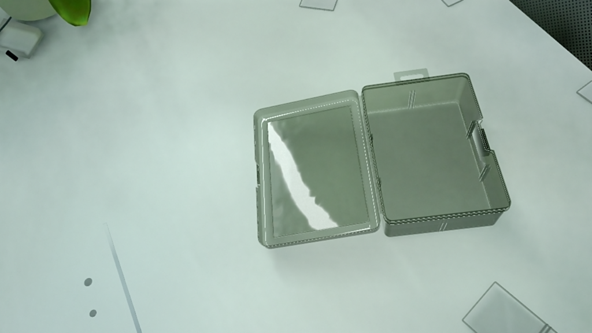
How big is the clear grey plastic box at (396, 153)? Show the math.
Real size ≈ 23.5 cm
Opposite edges: (256, 169), (488, 143)
Size in the image = sqrt((488 - 256)^2 + (169 - 143)^2) = 233 px
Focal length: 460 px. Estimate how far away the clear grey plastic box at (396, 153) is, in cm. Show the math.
Depth = focal length * real size / size in the image = 460 * 23.5 / 233 = 46.4 cm
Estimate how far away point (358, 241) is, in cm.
46.1
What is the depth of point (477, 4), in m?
0.59
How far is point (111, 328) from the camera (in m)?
0.45
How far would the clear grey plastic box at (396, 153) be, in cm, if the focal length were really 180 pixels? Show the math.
Depth = focal length * real size / size in the image = 180 * 23.5 / 233 = 18.2 cm
